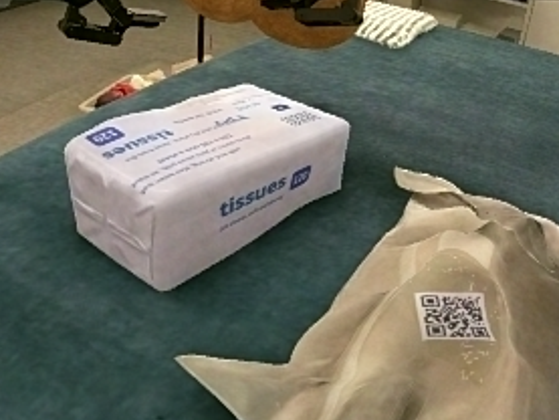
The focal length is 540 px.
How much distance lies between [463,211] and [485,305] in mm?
97

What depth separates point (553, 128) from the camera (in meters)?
0.726

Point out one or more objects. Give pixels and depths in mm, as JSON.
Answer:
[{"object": "white tissue pack", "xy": [233, 164], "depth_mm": 403}, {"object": "off-white bag", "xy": [390, 372], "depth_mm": 269}]

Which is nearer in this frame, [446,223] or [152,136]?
[446,223]

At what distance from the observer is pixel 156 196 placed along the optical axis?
0.367 metres

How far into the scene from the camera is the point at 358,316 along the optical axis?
1.059 feet

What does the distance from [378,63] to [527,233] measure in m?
0.567

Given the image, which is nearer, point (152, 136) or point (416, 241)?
point (416, 241)

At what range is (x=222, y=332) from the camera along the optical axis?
371 millimetres

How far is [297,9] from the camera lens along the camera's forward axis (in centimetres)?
47.7

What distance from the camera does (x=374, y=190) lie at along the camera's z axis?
0.541 m

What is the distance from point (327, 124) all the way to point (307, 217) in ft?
0.286

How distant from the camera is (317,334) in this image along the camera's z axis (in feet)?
1.063

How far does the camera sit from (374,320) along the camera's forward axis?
0.303 m

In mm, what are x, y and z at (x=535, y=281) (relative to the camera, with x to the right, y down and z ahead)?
(184, 54, 359)

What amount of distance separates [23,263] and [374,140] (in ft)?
1.371

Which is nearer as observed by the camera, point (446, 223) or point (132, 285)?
point (446, 223)

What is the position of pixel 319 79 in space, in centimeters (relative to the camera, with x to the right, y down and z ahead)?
(5.8, -19.9, 81.6)
